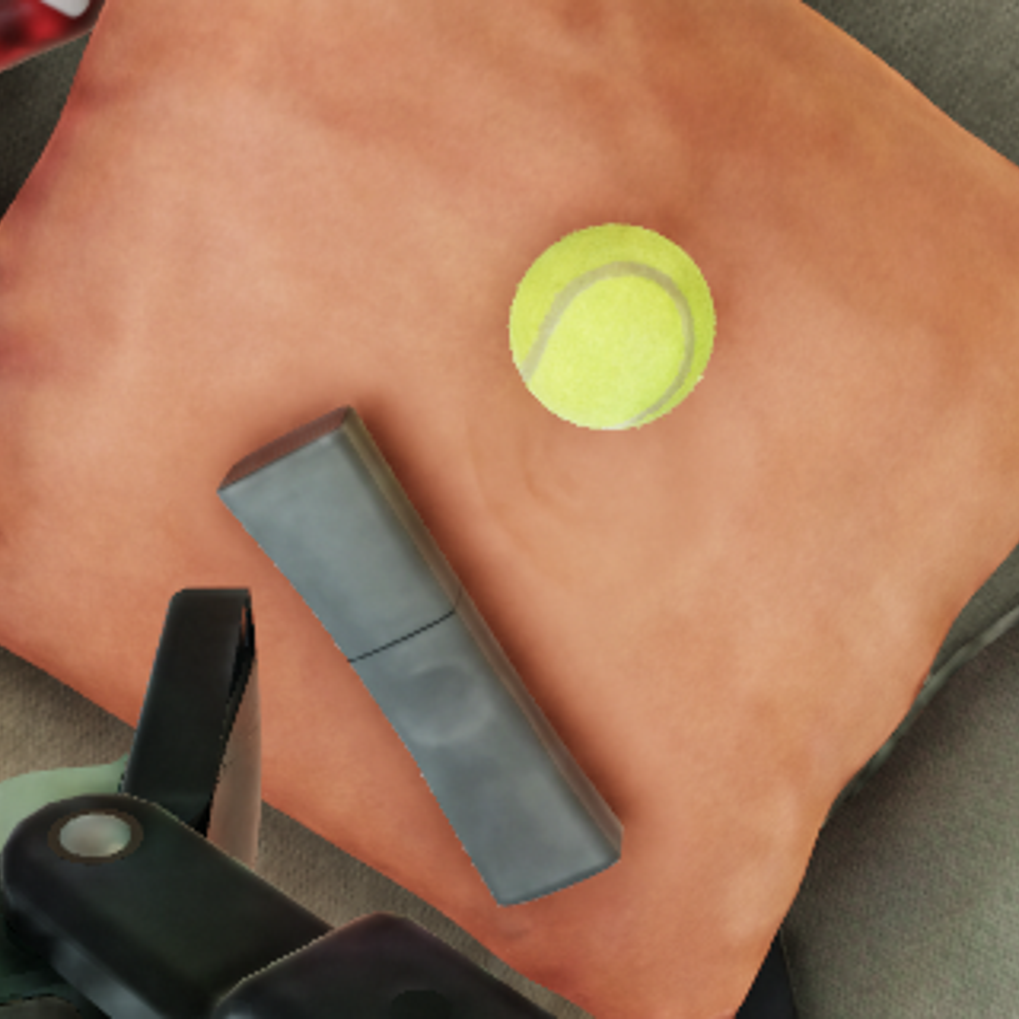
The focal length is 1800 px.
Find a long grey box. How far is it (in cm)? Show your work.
Location: (527, 832)
Opposite edges: (277, 437), (566, 888)
Size in pixels = √((566 − 277)² + (888 − 437)²) = 536 px
Real size ≈ 19.2 cm
Distance = focal length × real size / size in pixels = 1800 × 19.2 / 536 = 64.5 cm
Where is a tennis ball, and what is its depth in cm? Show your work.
Location: (632, 351)
Opposite edges: (539, 400), (685, 255)
Size in pixels = √((685 − 539)² + (400 − 255)²) = 206 px
Real size ≈ 6.3 cm
Distance = focal length × real size / size in pixels = 1800 × 6.3 / 206 = 55.0 cm
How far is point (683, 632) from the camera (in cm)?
63.2
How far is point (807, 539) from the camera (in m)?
0.634
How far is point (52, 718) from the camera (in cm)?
69.0
